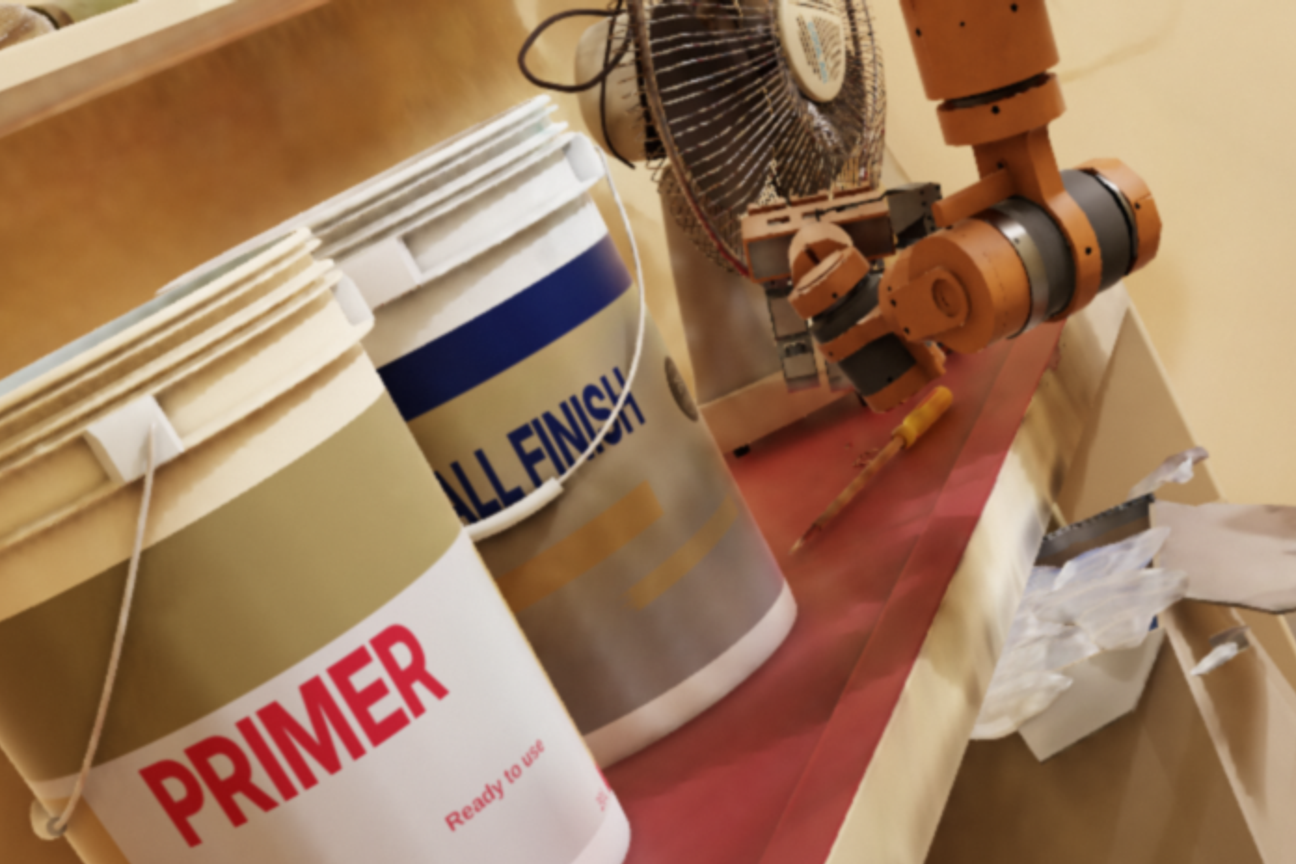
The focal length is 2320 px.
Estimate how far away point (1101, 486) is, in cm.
236.8
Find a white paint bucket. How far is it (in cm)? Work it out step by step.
Location: (280, 695)
Opposite edges: (34, 793), (485, 565)
Apparent size = sqrt((485 - 34)^2 + (793 - 565)^2) = 505 px
Physical size ≈ 27.0 cm
Depth = focal length * physical size / apparent size = 2320 * 27.0 / 505 = 124.0 cm
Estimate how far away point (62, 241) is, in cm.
159.8
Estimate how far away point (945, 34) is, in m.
1.319
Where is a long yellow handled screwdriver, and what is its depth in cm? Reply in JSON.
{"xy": [930, 405], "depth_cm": 196.1}
